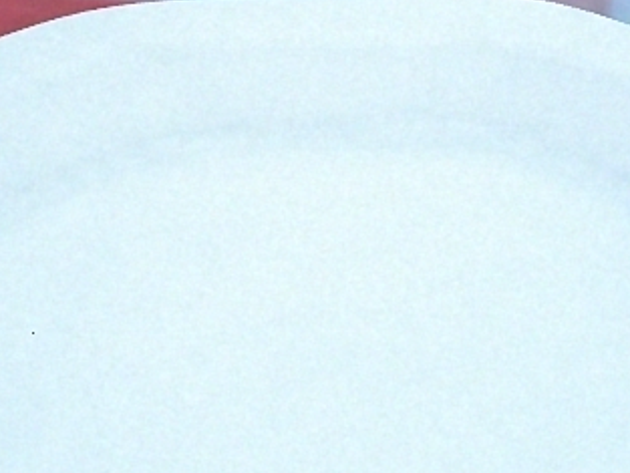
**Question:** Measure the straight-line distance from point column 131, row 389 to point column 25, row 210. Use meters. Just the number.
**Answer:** 0.047

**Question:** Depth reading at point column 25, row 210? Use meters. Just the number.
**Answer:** 0.406

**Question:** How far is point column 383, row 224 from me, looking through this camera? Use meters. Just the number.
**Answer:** 0.404

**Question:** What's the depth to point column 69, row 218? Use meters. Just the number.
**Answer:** 0.405

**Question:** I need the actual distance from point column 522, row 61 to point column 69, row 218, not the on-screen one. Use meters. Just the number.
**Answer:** 0.083

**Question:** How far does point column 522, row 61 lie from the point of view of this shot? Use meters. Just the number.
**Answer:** 0.426

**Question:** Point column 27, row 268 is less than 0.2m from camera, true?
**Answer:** No

